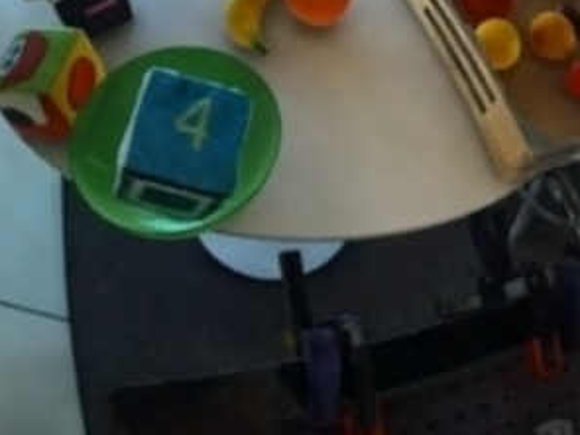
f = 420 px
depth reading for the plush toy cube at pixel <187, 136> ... 0.262 meters
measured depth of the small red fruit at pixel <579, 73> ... 0.380 meters
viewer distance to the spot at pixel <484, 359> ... 0.333 meters
